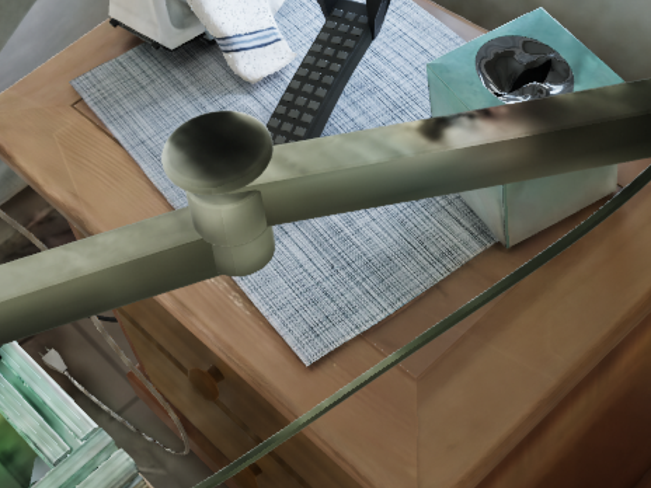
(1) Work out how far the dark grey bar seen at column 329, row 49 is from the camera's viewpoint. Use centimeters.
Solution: 104.4 cm
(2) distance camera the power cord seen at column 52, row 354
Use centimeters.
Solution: 169.8 cm
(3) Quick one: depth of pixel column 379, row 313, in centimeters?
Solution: 93.3 cm
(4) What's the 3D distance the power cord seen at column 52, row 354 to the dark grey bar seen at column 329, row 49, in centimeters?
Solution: 84.7 cm
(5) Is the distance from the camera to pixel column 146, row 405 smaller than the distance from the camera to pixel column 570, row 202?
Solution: no
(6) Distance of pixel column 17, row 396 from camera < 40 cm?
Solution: no
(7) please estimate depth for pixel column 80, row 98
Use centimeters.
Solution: 114.8 cm
